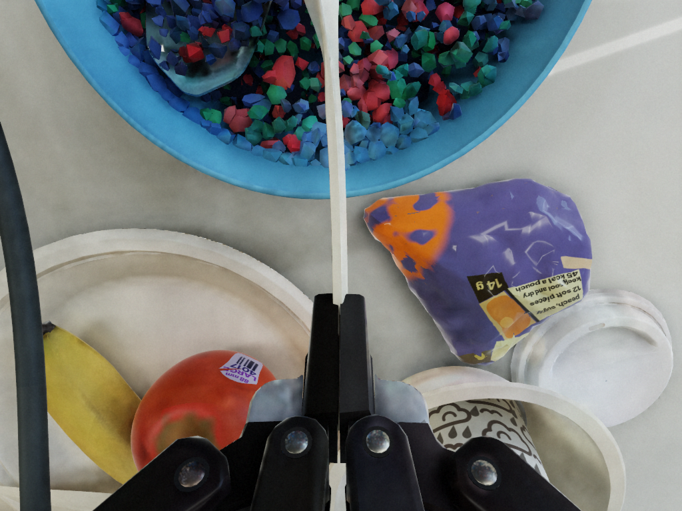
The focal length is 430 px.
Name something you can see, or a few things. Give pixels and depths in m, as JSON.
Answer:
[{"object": "transparent utensil", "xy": [237, 62], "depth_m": 0.149}, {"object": "blue bowl", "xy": [85, 29], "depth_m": 0.140}, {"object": "dark grey tube", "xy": [36, 440], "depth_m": 0.138}, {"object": "purple packet", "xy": [506, 245], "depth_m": 0.196}]

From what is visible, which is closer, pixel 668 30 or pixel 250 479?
pixel 250 479

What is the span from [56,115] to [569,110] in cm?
24.5

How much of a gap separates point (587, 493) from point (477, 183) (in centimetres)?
17.7

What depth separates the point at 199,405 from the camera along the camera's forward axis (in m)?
0.191

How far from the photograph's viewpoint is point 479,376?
224 millimetres

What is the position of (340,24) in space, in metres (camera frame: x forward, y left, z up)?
(0.154, 0.000, 0.083)

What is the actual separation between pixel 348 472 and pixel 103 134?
0.199 metres

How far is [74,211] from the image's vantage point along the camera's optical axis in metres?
0.218

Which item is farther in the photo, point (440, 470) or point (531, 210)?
point (531, 210)

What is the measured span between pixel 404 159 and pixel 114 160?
5.72 inches

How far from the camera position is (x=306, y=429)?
3.21 inches

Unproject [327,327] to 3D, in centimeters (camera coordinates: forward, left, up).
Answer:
(10.5, 0.3, -1.8)

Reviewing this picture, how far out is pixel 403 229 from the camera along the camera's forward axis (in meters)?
0.201

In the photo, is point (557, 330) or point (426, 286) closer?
point (426, 286)

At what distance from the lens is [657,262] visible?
0.232 meters

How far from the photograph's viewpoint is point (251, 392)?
7.93 inches

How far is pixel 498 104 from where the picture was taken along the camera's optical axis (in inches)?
5.75
